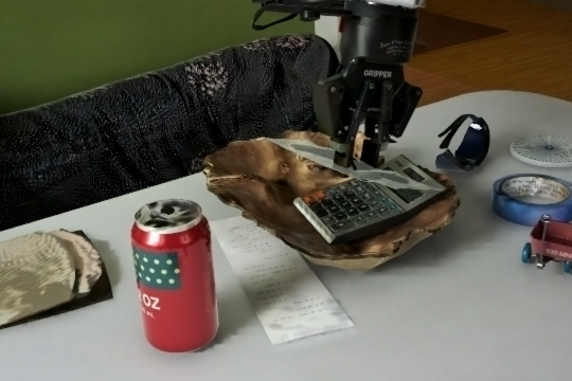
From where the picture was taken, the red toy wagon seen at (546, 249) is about 74 cm away.
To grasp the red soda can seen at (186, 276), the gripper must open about 6 cm.
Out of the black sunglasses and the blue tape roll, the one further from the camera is the black sunglasses.
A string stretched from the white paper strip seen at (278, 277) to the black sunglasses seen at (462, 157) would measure 37 cm.
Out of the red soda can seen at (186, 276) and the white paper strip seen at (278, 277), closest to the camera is the red soda can.
